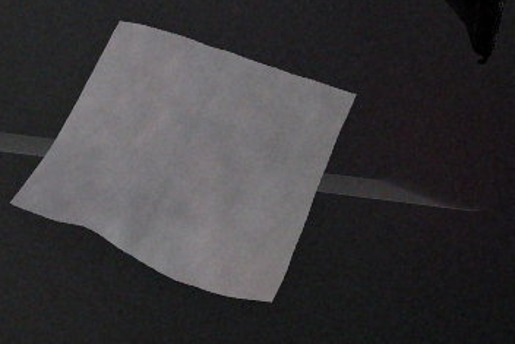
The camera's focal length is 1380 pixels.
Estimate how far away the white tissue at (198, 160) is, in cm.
55.6
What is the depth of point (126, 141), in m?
0.55
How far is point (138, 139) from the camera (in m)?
0.55
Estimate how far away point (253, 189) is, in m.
0.53
